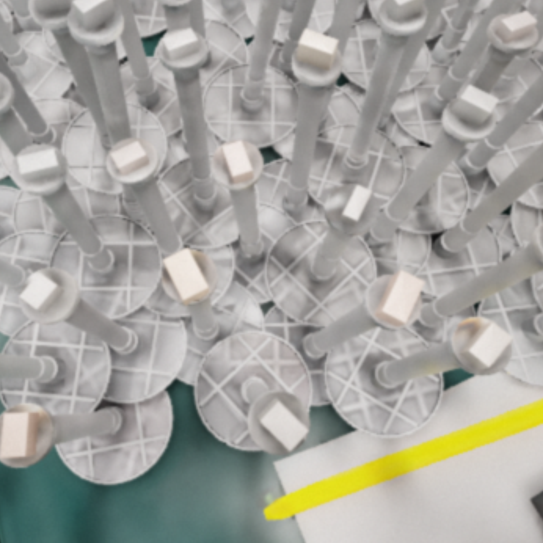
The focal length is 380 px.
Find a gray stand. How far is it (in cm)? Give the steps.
Position in the image: (273, 385)
Edges: (253, 331), (253, 450)
Size in the image = 450 − 331 = 119 px
Real size ≈ 9.6 cm
Distance from the camera = focal length × real size ÷ size in the image = 380 × 9.6 ÷ 119 = 30.7 cm
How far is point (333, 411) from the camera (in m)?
0.31
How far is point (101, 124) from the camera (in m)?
0.31
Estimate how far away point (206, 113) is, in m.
0.36
